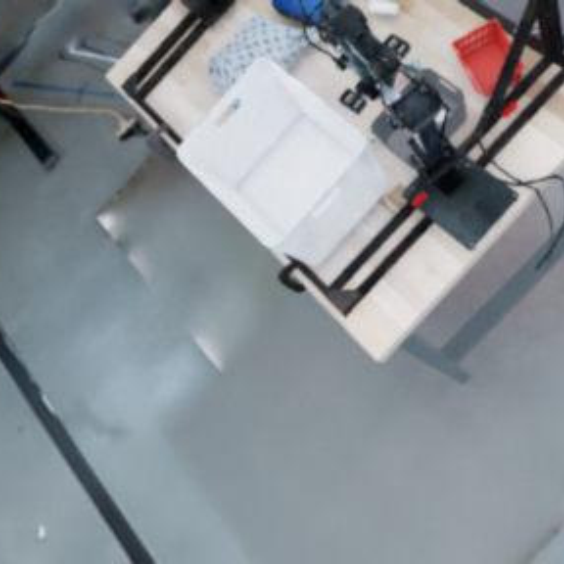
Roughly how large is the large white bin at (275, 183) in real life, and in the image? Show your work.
True size ≈ 41.2 cm
Edge pixels: (217, 102), (354, 226)
Apparent size = √((354 − 217)² + (226 − 102)²) = 185 px
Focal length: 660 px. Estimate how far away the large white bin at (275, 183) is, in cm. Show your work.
Distance from the camera = focal length × true size ÷ apparent size = 660 × 41.2 ÷ 185 = 147.0 cm
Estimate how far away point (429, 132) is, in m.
1.19
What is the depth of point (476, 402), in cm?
214.5
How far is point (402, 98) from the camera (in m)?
1.07
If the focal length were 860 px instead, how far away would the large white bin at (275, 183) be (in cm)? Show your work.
Distance from the camera = focal length × true size ÷ apparent size = 860 × 41.2 ÷ 185 = 191.5 cm
